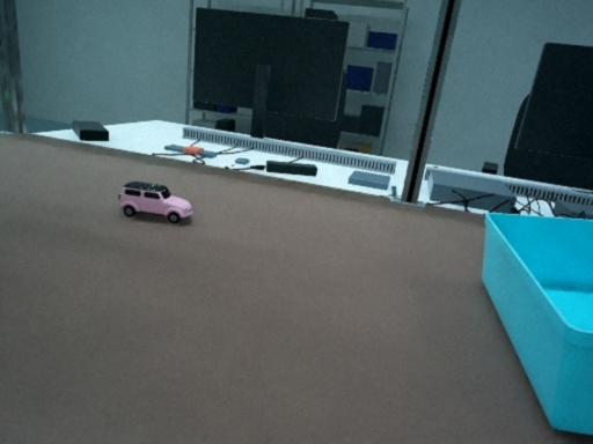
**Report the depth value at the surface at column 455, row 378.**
42.3 centimetres.

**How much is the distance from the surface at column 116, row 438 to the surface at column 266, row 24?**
155.2 centimetres.

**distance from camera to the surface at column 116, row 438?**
31.0 centimetres.

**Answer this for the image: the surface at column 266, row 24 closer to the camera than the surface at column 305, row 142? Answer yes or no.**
Yes.

